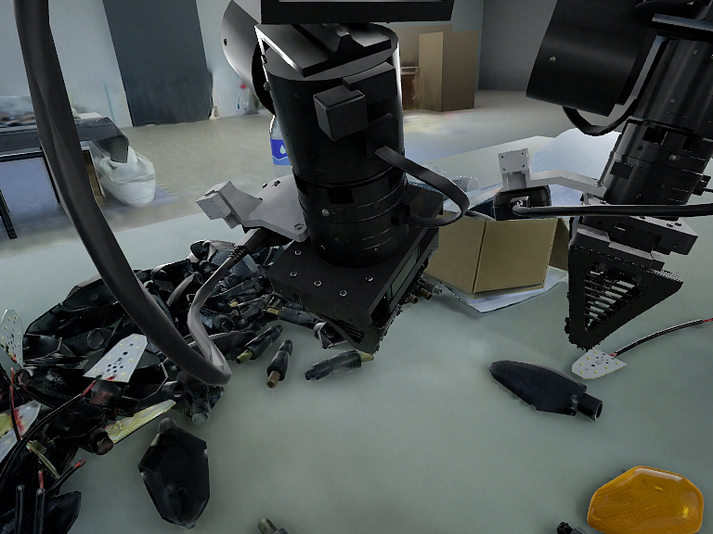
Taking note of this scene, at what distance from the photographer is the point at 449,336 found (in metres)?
0.49

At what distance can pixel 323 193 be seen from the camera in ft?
0.69

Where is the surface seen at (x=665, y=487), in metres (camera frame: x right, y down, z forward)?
(0.203, 0.145, 0.298)

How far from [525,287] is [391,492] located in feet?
1.06

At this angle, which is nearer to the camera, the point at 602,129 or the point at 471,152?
the point at 602,129

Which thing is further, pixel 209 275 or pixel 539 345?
pixel 209 275

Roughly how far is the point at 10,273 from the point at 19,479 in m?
0.48

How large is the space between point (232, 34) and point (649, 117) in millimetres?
261

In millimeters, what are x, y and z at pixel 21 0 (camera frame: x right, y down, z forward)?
(-62, -50, 84)

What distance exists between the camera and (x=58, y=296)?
0.62m

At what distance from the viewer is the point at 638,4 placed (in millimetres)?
273

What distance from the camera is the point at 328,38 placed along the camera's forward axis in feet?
0.58

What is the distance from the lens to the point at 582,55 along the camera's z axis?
293mm

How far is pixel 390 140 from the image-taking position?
0.622ft

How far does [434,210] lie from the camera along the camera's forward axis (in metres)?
0.27

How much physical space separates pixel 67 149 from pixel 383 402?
1.164ft

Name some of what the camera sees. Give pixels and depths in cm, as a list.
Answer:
- connector sleeve [348,362]: 43.6 cm
- lamp housing [168,476]: 33.6 cm

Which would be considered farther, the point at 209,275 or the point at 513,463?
the point at 209,275
